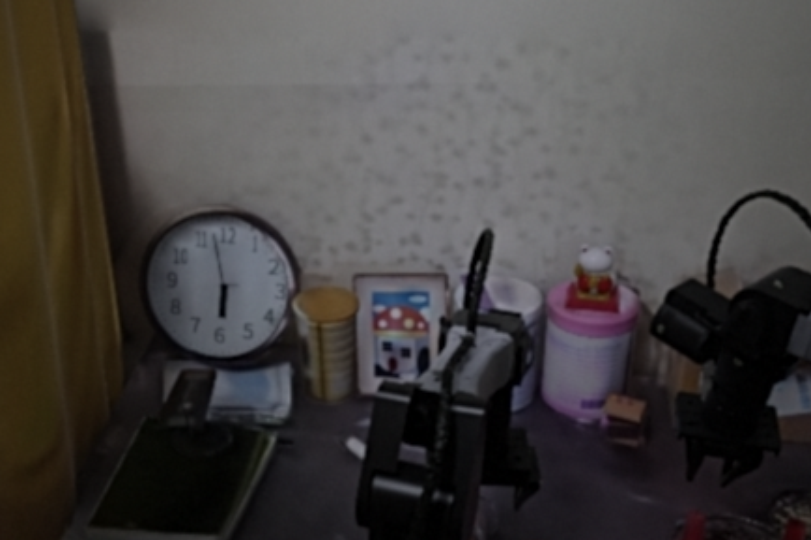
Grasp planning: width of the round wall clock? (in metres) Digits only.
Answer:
0.28
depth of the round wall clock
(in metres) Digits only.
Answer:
1.74
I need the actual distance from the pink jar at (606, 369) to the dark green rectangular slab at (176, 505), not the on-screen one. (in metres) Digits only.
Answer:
0.66
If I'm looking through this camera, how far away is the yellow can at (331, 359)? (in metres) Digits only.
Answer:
1.64
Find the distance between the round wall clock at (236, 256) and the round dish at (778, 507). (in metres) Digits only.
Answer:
0.87
